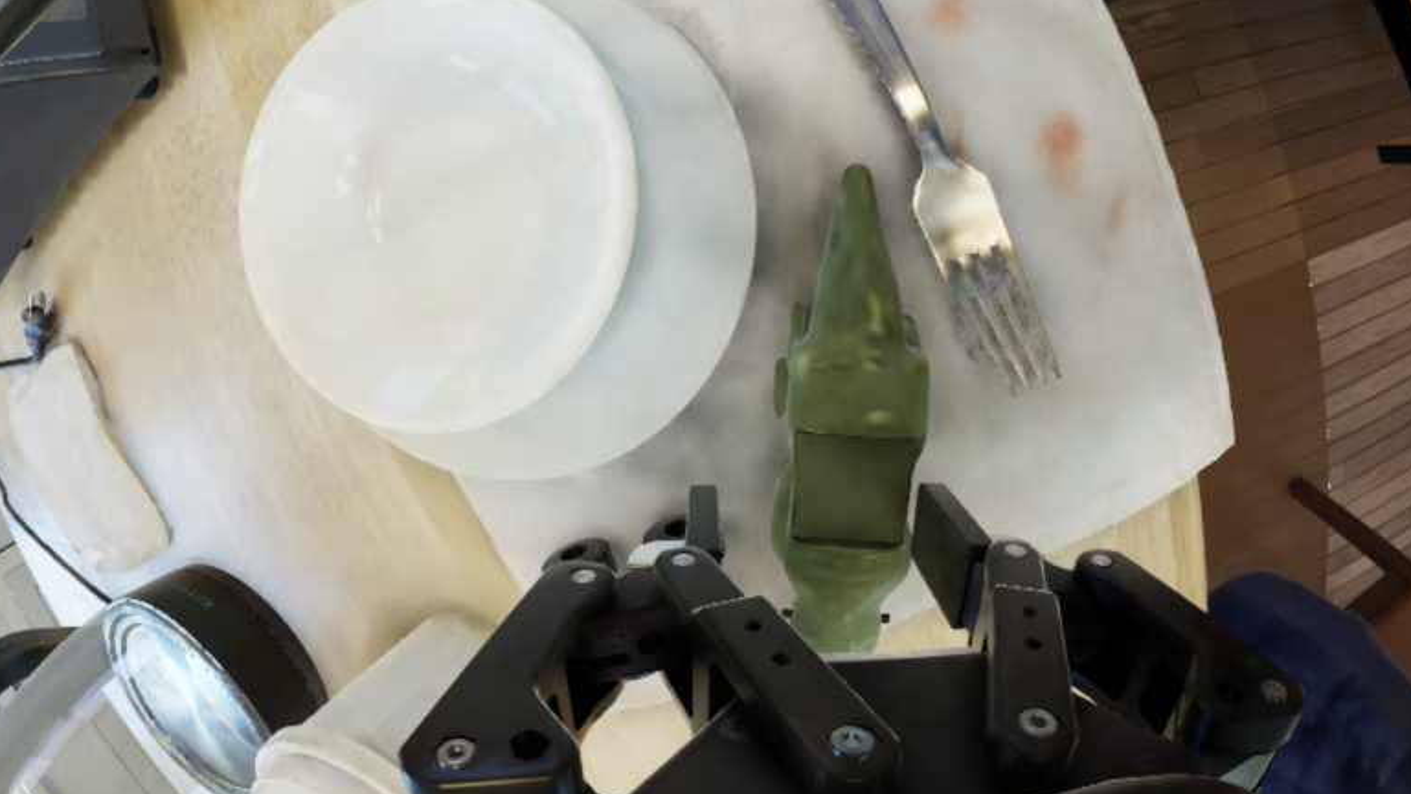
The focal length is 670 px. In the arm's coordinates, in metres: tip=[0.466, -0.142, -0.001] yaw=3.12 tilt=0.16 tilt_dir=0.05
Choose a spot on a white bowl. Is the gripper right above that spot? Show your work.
White bowl: pixel (489, 146)
Going straight down, the gripper lands at: (815, 506)
Offset right in the picture ≈ -0.108 m
Offset up in the picture ≈ 0.103 m
Picture right, in the arm's axes = (cos(yaw), sin(yaw)) = (cos(3.12), sin(3.12)) = (-1.000, 0.022)
Picture up, in the arm's axes = (-sin(yaw), cos(yaw)) = (-0.022, -1.000)
Move = offset right × picture right + offset up × picture up = -0.108 × (-1.000, 0.022) + 0.103 × (-0.022, -1.000) = (0.106, -0.105) m
Target = tip + move = (0.466, -0.142) + (0.106, -0.105) = (0.572, -0.247) m
Distance to move = √(0.106² + (-0.105)²) = 0.149 m
Lined up (within 0.02 m)? 0.149 ≥ 0.02, so no
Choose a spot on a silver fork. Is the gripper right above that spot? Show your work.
Silver fork: pixel (972, 212)
Going straight down, the gripper lands at: (815, 506)
Offset right in the picture ≈ 0.048 m
Offset up in the picture ≈ 0.080 m
Picture right, in the arm's axes = (cos(yaw), sin(yaw)) = (cos(3.12), sin(3.12)) = (-1.000, 0.022)
Picture up, in the arm's axes = (-sin(yaw), cos(yaw)) = (-0.022, -1.000)
Move = offset right × picture right + offset up × picture up = 0.048 × (-1.000, 0.022) + 0.080 × (-0.022, -1.000) = (-0.050, -0.079) m
Target = tip + move = (0.466, -0.142) + (-0.050, -0.079) = (0.416, -0.221) m
Distance to move = √((-0.050)² + (-0.079)²) = 0.093 m
Lined up (within 0.02 m)? 0.093 ≥ 0.02, so no
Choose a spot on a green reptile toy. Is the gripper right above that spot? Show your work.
Green reptile toy: pixel (857, 355)
Going straight down, the gripper lands at: (815, 506)
Offset right in the picture ≈ 0.009 m
Offset up in the picture ≈ 0.041 m
Picture right, in the arm's axes = (cos(yaw), sin(yaw)) = (cos(3.12), sin(3.12)) = (-1.000, 0.022)
Picture up, in the arm's axes = (-sin(yaw), cos(yaw)) = (-0.022, -1.000)
Move = offset right × picture right + offset up × picture up = 0.009 × (-1.000, 0.022) + 0.041 × (-0.022, -1.000) = (-0.010, -0.041) m
Target = tip + move = (0.466, -0.142) + (-0.010, -0.041) = (0.456, -0.183) m
Distance to move = √((-0.010)² + (-0.041)²) = 0.042 m
Lined up (within 0.02 m)? 0.042 ≥ 0.02, so no
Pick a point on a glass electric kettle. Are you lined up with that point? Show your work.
Glass electric kettle: pixel (164, 697)
Going straight down, the gripper lands at: (815, 506)
Offset right in the picture ≈ -0.270 m
Offset up in the picture ≈ -0.103 m
Picture right, in the arm's axes = (cos(yaw), sin(yaw)) = (cos(3.12), sin(3.12)) = (-1.000, 0.022)
Picture up, in the arm's axes = (-sin(yaw), cos(yaw)) = (-0.022, -1.000)
Move = offset right × picture right + offset up × picture up = -0.270 × (-1.000, 0.022) + (-0.103) × (-0.022, -1.000) = (0.272, 0.097) m
Target = tip + move = (0.466, -0.142) + (0.272, 0.097) = (0.738, -0.045) m
Distance to move = √(0.272² + 0.097²) = 0.289 m
Lined up (within 0.02 m)? 0.289 ≥ 0.02, so no
